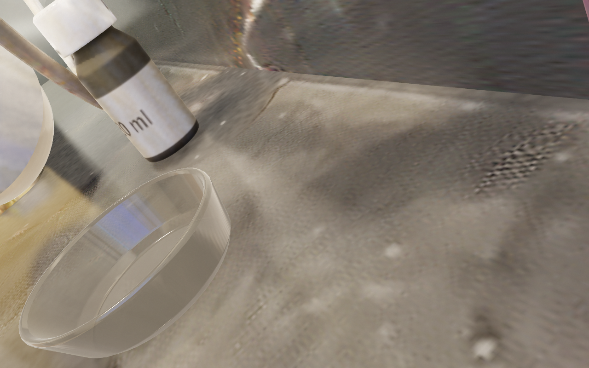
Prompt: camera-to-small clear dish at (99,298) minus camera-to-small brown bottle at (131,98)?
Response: -6.0 centimeters

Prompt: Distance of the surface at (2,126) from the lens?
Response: 22.5 centimeters

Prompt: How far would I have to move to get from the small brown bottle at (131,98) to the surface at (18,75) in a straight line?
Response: 6.1 centimeters

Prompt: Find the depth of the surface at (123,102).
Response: 21.8 centimeters

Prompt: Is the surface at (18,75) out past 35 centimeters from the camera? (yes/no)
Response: no

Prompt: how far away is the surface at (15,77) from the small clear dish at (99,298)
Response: 12.8 centimeters

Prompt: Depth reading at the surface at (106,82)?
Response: 21.3 centimeters

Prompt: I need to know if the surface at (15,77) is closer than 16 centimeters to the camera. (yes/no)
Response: no

